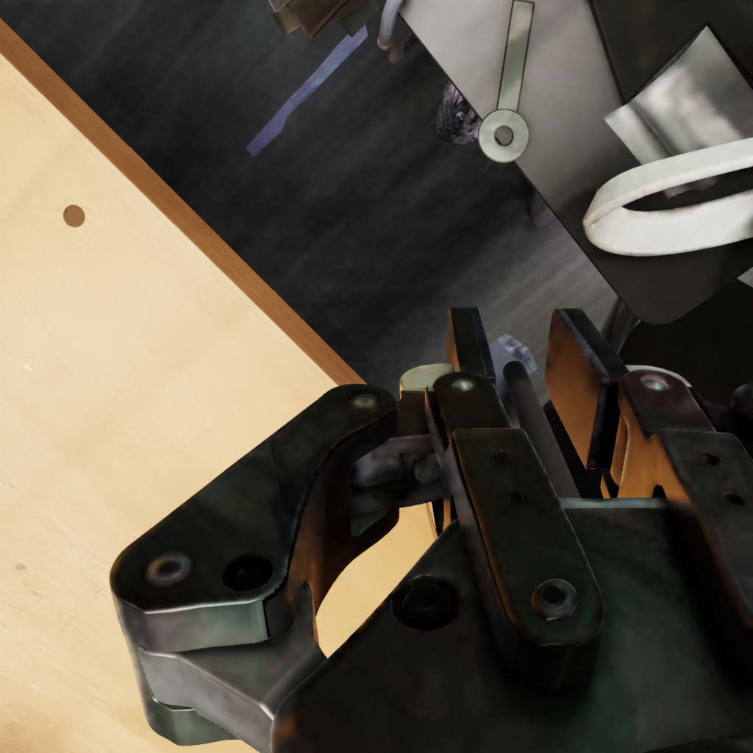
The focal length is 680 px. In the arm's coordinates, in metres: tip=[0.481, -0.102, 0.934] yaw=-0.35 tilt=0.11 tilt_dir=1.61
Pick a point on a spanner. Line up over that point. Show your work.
Spanner: at (516, 145)
Spot straight below the gripper: (429, 143)
Gap right in the image ≈ 0.014 m
Gap up in the image ≈ 0.041 m
Image right, in the arm's axes = (cos(yaw), sin(yaw)) = (cos(-0.35), sin(-0.35)) = (0.939, -0.343)
Image up, in the arm's axes = (-sin(yaw), cos(yaw)) = (0.343, 0.939)
Move = gap right × image right + gap up × image up = 0.014 × (0.939, -0.343) + 0.041 × (0.343, 0.939) = (0.027, 0.034) m
Target = tip + move = (0.481, -0.102) + (0.027, 0.034) = (0.508, -0.068) m
Length of the move = √(0.027² + 0.034²) = 0.043 m
Lined up already (within 0.02 m)? 0.043 ≥ 0.02, so no
